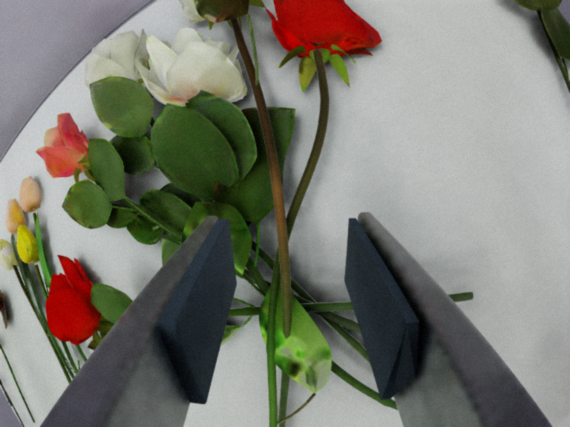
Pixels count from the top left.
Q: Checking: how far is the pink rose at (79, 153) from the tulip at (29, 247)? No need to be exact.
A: Close to 14 centimetres.
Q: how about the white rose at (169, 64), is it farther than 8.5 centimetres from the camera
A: yes
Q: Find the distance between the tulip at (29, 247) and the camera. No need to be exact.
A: About 20 centimetres from the camera.
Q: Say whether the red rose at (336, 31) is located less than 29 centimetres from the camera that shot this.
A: yes
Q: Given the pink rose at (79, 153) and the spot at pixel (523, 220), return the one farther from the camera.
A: the pink rose at (79, 153)
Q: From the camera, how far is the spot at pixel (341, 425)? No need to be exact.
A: Depth: 17 centimetres.
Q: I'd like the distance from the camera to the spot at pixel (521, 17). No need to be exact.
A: Close to 14 centimetres.
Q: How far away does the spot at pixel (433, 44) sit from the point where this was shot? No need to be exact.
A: About 16 centimetres from the camera.
